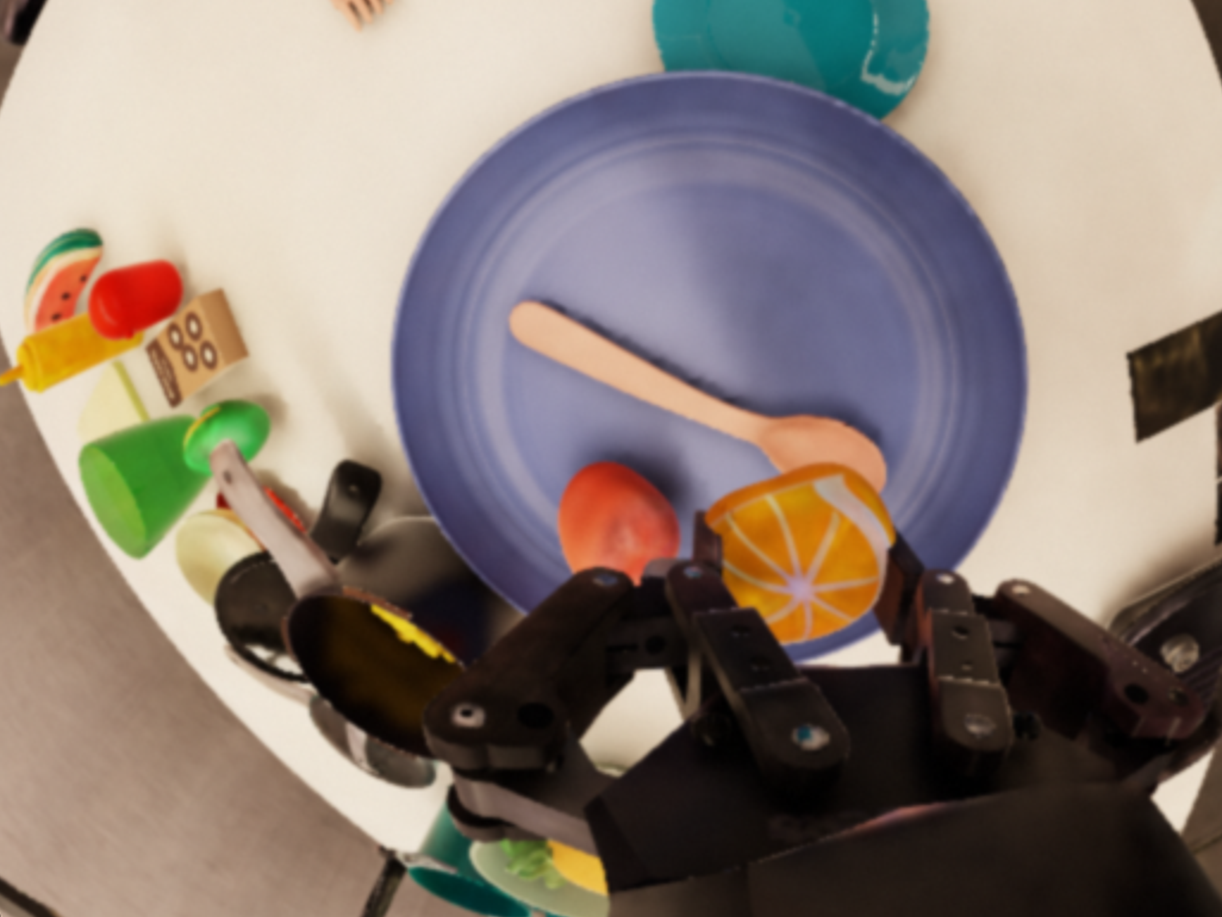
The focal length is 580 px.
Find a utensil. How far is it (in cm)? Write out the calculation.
Location: (570, 337)
Edges: (510, 329), (885, 475)
Size in the image = sqrt((885 - 510)^2 + (475 - 329)^2) = 402 px
True size ≈ 16.6 cm
Depth = focal length * true size / size in the image = 580 * 16.6 / 402 = 24.0 cm
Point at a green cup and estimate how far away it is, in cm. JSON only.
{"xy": [148, 482], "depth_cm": 22.0}
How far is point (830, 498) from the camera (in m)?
0.144
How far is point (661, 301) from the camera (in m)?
0.220
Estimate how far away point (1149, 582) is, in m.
0.260
